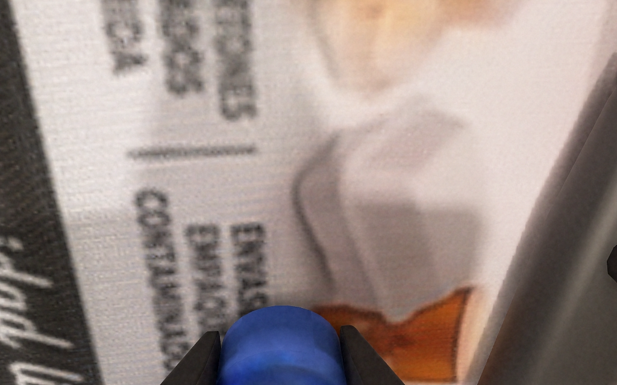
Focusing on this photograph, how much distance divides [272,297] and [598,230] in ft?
0.23

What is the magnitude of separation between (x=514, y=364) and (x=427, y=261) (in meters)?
0.03

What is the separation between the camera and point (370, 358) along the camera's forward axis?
0.277 feet

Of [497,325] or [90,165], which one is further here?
[497,325]

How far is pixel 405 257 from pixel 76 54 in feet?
0.26

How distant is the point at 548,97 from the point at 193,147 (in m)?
0.07

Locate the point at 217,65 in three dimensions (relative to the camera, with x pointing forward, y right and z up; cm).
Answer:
(8.4, -1.7, 2.4)

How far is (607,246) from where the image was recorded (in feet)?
0.28

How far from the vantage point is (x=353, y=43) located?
0.273 feet

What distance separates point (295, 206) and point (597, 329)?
6.9cm

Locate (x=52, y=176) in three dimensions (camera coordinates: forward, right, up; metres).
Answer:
(0.089, -0.052, 0.003)

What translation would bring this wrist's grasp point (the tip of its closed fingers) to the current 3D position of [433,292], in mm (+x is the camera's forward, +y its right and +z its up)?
(1, 37, 13)

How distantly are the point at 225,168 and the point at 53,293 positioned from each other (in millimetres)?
50

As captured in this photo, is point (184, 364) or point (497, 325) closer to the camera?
point (184, 364)

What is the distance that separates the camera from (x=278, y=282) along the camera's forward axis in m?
0.10

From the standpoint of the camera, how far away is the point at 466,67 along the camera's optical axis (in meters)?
0.09

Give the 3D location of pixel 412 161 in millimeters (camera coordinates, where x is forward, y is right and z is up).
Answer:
(93, 22, 7)

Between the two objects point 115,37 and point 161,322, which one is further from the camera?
point 161,322

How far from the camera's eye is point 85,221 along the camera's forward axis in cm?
9.3

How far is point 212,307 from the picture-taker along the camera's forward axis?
10.4 centimetres

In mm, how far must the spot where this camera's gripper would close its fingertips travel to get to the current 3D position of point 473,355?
51

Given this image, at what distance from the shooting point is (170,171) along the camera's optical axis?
0.09 m

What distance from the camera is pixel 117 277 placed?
99mm

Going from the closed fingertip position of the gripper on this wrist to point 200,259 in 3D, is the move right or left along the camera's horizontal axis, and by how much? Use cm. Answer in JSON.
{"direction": "left", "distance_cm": 1.8}
